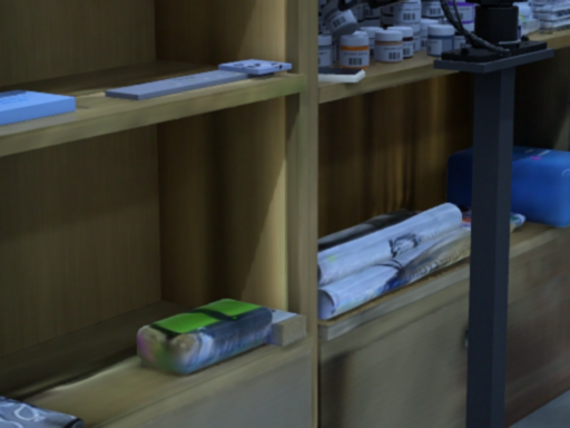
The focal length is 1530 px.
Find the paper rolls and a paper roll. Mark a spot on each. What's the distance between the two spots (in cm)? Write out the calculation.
Paper rolls: pixel (453, 249), depth ≈ 269.8 cm
Paper roll: pixel (413, 234), depth ≈ 263.7 cm
Offset in the image plane ≈ 8.0 cm
Depth offset = 269.8 - 263.7 = 6.1 cm
Straight-line distance = sqrt(offset in the image plane^2 + depth offset^2) = sqrt(8.0^2 + 6.1^2) = 10.1 cm
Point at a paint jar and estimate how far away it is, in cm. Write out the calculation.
Pixel: (391, 56)
Opposite edges: (374, 51), (402, 51)
Size in the image = 402 - 374 = 28 px
Real size ≈ 4.8 cm
Distance from the camera = focal length * real size / size in the image = 1530 * 4.8 / 28 = 262.3 cm
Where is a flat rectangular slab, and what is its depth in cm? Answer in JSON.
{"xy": [219, 76], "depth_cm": 219.8}
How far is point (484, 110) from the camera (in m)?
2.20
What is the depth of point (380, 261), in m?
2.57
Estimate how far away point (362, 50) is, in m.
2.50
